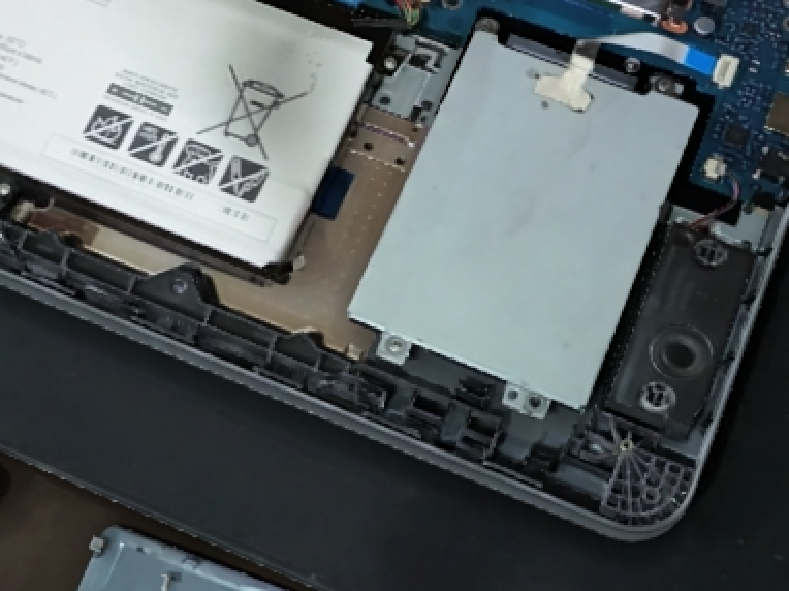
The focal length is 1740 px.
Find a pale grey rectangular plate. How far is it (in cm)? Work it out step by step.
Position in the image: (531, 313)
Endpoints: (411, 173), (641, 262)
Size in the image = √((641 - 411)² + (262 - 173)²) = 247 px
Real size ≈ 7.1 cm
Depth = focal length · real size / size in the image = 1740 · 7.1 / 247 = 50.0 cm
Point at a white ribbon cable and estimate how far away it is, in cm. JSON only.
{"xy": [651, 42], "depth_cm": 53.1}
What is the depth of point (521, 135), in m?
0.517
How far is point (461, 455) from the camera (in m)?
0.485
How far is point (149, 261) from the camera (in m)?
0.514
